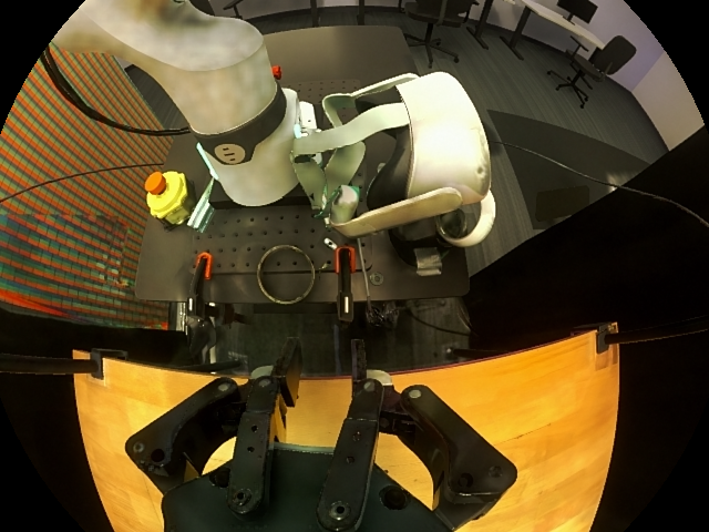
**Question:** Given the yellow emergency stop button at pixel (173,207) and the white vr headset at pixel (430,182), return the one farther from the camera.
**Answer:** The yellow emergency stop button

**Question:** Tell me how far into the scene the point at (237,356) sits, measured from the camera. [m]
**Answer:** Approx. 1.140 m

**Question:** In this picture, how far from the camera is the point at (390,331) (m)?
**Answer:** Approx. 1.182 m

